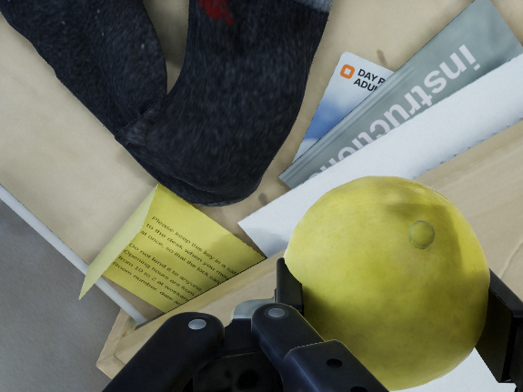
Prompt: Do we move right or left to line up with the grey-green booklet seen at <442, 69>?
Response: Right

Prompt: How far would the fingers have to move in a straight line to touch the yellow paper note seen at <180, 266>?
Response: Around 21.9cm

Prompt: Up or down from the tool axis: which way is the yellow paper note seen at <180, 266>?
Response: Down

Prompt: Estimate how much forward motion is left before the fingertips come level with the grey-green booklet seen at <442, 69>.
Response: Around 13.8cm

